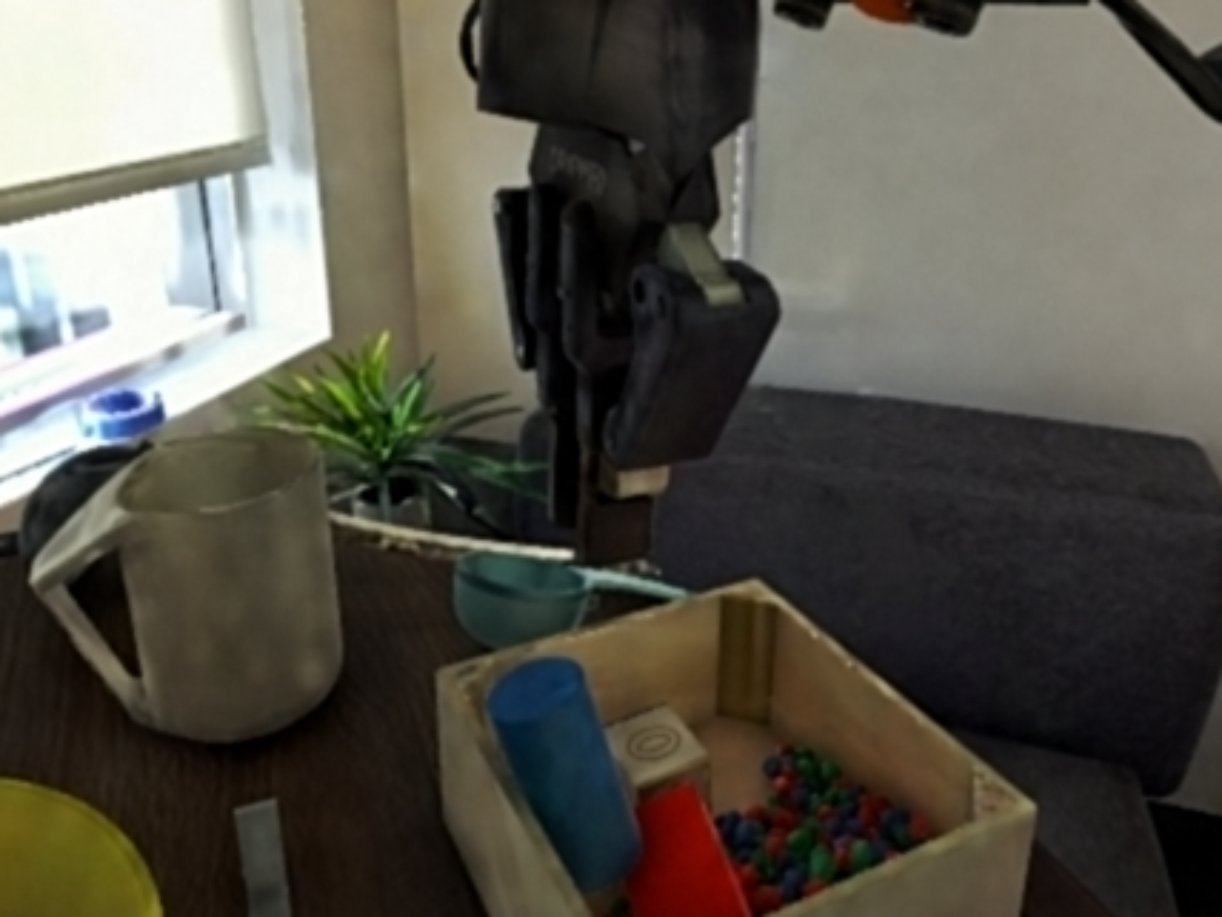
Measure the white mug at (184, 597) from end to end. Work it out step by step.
True size ≈ 11.8 cm
Endpoints: (168, 443), (199, 739)
Size in pixels = √((199 - 168)² + (739 - 443)²) = 298 px
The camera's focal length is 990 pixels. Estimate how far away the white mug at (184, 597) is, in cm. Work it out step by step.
Depth = focal length · true size / size in pixels = 990 · 11.8 / 298 = 39.2 cm
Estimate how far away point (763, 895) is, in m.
0.300
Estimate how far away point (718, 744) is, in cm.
37.5
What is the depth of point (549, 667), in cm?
28.5
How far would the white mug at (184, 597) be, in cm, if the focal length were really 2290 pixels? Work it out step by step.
Depth = focal length · true size / size in pixels = 2290 · 11.8 / 298 = 90.7 cm
